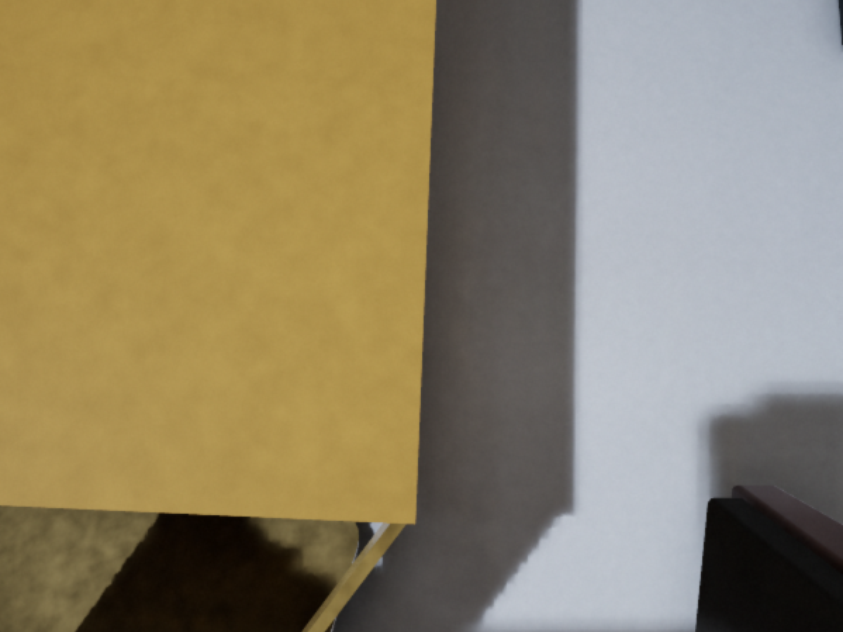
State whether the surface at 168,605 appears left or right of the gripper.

Relative to the end effector, the surface at 168,605 falls on the left.

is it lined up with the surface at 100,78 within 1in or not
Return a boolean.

false

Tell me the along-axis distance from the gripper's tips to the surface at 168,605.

The fingertips would come level with the surface at 168,605 after a forward move of 1.6cm.

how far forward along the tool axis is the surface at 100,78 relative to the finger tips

The surface at 100,78 lies ahead of the gripper tips, along the gripper axis, by 0.6cm.

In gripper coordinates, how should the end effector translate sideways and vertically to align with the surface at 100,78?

To line the gripper up with the surface at 100,78 in its own frame, it should move 2.4cm to the left and 5.3cm up.

